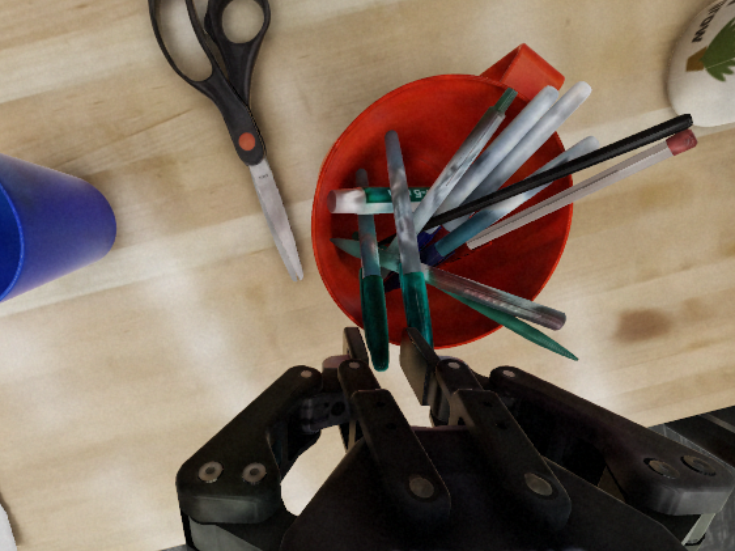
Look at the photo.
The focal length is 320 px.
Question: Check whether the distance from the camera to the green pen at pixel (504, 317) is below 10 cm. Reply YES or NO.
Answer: NO

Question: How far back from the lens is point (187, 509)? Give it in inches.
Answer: ~2.5 in

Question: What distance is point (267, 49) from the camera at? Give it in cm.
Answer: ~21.6 cm

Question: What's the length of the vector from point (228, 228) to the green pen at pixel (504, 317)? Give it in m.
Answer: ~0.191 m

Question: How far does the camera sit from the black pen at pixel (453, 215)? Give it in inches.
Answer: ~7.8 in

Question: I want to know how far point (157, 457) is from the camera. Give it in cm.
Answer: ~24.7 cm

